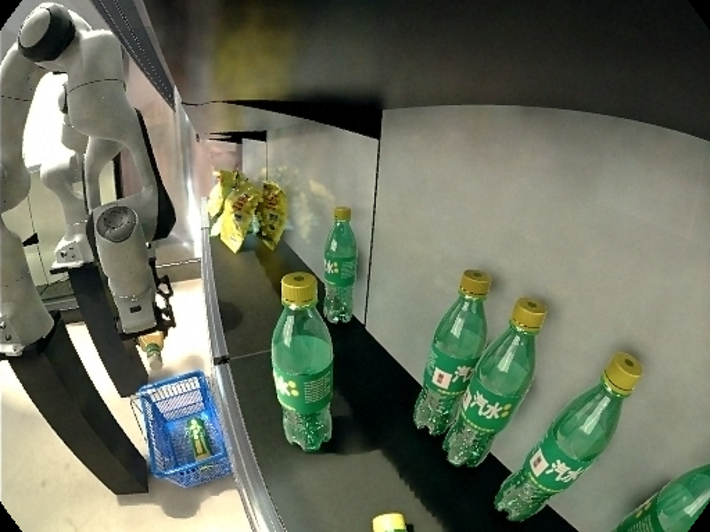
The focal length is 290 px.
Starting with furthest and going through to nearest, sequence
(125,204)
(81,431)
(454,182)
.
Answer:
(81,431) → (125,204) → (454,182)

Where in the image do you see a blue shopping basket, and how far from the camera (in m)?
(164, 453), 0.687 m

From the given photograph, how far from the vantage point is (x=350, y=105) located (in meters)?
0.396

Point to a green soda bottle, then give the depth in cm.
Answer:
(302, 387), 25.8 cm

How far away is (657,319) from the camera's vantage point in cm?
13.9

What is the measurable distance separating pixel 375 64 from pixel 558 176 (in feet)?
0.594

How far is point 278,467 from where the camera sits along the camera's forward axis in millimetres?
287

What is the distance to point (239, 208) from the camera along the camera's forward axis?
2.916 ft

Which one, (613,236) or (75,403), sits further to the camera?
(75,403)

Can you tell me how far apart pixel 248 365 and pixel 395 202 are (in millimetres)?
355

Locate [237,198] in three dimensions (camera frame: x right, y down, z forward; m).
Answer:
(-0.387, -0.222, 0.900)

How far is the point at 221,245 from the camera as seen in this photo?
959mm

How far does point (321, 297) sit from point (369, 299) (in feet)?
0.569

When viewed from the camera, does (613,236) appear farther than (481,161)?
No

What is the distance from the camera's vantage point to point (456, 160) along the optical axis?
0.313 metres

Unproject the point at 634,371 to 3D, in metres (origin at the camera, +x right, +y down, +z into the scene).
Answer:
(0.200, 0.076, 0.132)

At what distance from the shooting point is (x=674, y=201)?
11.8 centimetres

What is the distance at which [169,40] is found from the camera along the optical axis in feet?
0.318

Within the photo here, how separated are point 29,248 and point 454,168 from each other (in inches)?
101.11
